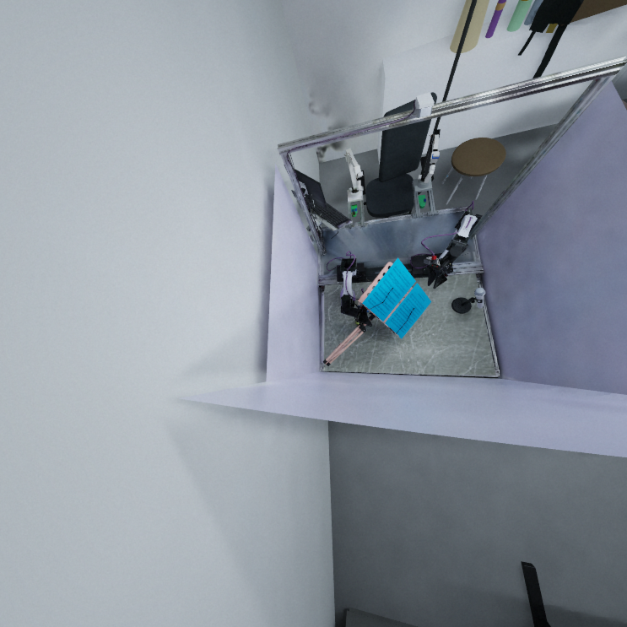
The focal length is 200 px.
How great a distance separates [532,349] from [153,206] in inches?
65.81

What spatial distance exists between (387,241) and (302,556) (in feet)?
7.073

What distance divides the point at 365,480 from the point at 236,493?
1.814 meters

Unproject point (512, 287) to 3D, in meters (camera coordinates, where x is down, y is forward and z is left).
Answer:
(-0.156, 1.148, -1.153)

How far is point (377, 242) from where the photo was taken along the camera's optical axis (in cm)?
166.1

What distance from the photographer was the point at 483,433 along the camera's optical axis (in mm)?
288

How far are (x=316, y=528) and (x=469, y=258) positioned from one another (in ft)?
7.362

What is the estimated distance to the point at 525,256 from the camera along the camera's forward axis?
104.9cm

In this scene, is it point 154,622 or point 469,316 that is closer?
point 154,622

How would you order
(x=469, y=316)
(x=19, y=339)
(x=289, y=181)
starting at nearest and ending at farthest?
(x=19, y=339) → (x=469, y=316) → (x=289, y=181)

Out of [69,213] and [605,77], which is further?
[605,77]

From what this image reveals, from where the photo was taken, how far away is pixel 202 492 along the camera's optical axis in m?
0.518

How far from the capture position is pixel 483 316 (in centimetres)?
135.2

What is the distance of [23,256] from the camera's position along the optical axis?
26.5 cm

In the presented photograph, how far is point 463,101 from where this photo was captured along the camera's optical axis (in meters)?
0.703

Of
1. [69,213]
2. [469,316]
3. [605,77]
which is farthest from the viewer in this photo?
[469,316]

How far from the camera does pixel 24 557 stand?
25.3 centimetres

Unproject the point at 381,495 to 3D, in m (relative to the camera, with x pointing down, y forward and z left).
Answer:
(1.700, 1.881, -0.639)

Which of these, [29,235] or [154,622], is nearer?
[29,235]

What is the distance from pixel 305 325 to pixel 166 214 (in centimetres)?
91.2

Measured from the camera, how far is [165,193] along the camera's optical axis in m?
0.476

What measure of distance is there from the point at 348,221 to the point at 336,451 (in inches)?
85.25

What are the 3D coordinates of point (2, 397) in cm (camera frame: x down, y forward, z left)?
(10.3, 24.4, 38.2)
